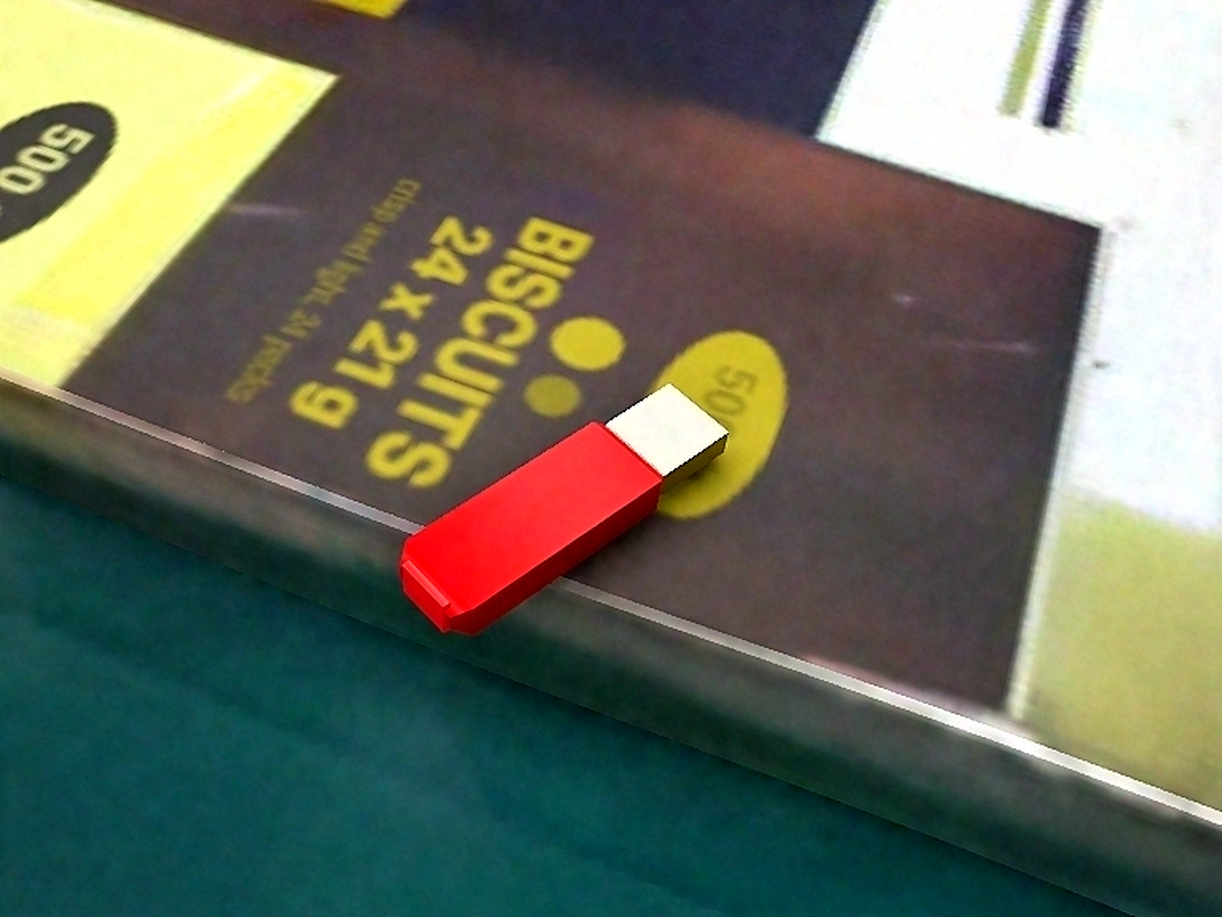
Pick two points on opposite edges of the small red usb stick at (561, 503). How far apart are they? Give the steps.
True size ~ 1.5 cm
Edge pixels: (531, 460), (594, 552)
Size in pixels = sqrt((594 - 531)**2 + (552 - 460)**2) = 112 px
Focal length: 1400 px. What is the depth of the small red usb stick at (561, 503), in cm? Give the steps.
Distance = focal length * true size / size in pixels = 1400 * 1.5 / 112 = 18.8 cm
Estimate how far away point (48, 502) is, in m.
0.215
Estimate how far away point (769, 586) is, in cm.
18.5
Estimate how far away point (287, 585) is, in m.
0.208
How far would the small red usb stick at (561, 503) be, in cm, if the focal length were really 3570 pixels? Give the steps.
Distance = focal length * true size / size in pixels = 3570 * 1.5 / 112 = 47.8 cm
